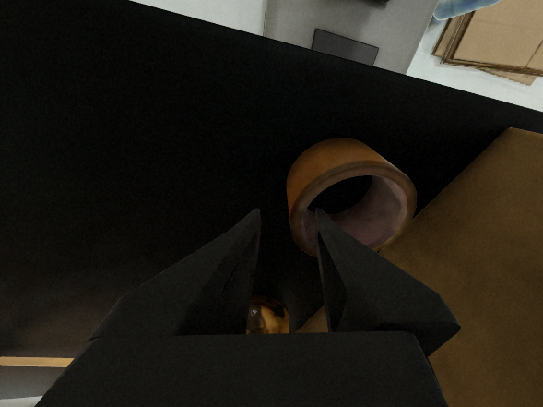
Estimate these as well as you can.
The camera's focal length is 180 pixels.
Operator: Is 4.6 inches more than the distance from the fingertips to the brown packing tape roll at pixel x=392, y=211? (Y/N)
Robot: Y
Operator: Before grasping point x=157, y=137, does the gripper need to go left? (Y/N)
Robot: Y
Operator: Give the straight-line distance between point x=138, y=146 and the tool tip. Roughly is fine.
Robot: approximately 5 inches
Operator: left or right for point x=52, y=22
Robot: left
